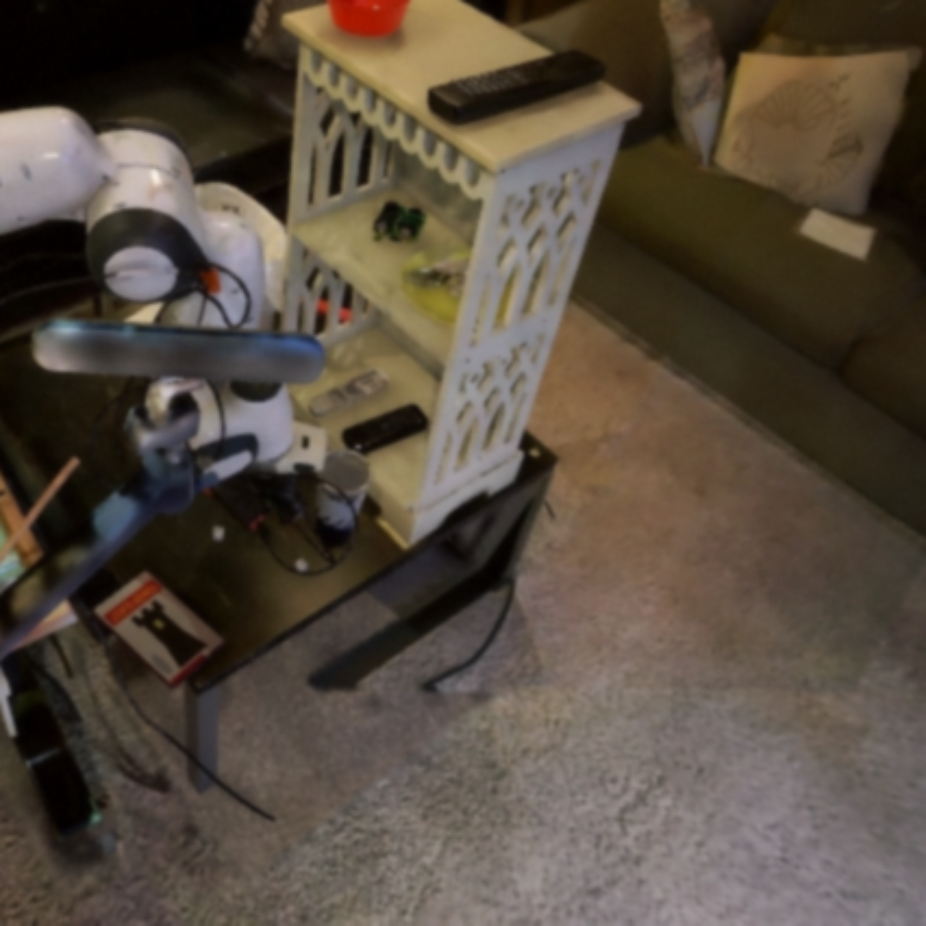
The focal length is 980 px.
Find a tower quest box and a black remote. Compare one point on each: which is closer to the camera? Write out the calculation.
Tower quest box: at (157, 646), depth ≈ 143.7 cm
Black remote: at (561, 70), depth ≈ 122.1 cm
Comparison: 122.1 < 143.7
Answer: black remote
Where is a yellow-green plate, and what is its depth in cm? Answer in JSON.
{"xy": [444, 309], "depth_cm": 143.9}
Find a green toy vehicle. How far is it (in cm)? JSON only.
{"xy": [392, 220], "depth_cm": 152.1}
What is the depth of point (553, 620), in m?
2.024
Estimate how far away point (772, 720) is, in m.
1.910
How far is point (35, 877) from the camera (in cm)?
157.2
